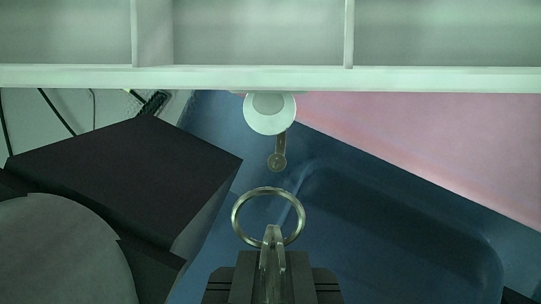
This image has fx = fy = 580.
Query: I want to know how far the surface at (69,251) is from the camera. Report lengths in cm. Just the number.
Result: 37
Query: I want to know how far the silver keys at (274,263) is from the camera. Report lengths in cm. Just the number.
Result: 15
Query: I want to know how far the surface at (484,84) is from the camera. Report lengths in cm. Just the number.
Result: 14
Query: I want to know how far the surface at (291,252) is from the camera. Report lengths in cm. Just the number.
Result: 16
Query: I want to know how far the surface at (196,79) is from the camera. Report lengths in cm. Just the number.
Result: 15
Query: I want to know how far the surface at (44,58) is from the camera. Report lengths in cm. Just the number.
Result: 20
